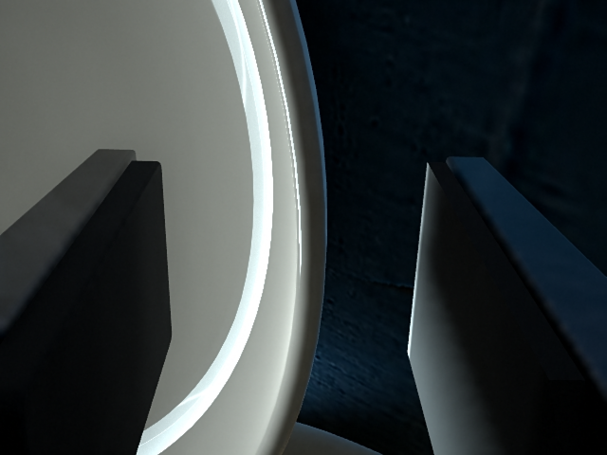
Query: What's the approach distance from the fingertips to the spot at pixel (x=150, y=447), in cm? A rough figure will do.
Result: 4 cm
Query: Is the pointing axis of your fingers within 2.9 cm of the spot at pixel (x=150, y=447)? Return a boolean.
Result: False
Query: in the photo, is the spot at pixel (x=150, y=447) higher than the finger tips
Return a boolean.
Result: False
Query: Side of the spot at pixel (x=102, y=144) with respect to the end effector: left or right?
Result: Left
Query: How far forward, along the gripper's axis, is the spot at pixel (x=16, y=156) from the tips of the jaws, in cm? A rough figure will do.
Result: 6 cm
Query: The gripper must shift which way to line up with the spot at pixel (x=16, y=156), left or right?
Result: Left
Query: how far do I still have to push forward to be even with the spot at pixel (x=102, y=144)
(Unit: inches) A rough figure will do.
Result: 2 in
